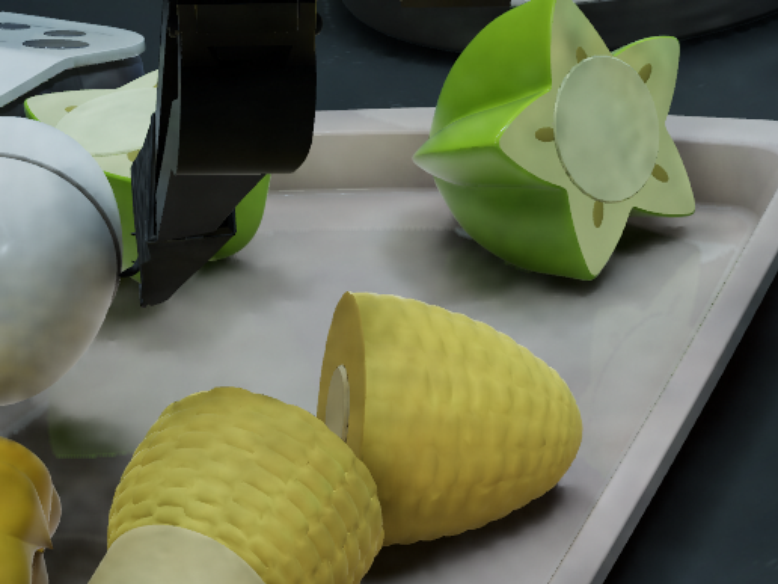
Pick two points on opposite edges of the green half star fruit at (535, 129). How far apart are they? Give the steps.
Physical size ~ 4.8 cm
Edge pixels: (438, 95), (690, 185)
Size in the image = sqrt((690 - 438)**2 + (185 - 95)**2) = 268 px
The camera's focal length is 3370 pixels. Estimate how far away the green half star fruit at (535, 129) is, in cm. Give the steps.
Distance = focal length * physical size / size in the image = 3370 * 4.8 / 268 = 60.4 cm
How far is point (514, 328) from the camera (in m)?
0.575
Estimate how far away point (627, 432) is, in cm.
53.6
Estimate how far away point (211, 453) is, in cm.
47.1
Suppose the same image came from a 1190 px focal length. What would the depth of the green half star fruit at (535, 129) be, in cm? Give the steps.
Distance = focal length * physical size / size in the image = 1190 * 4.8 / 268 = 21.3 cm
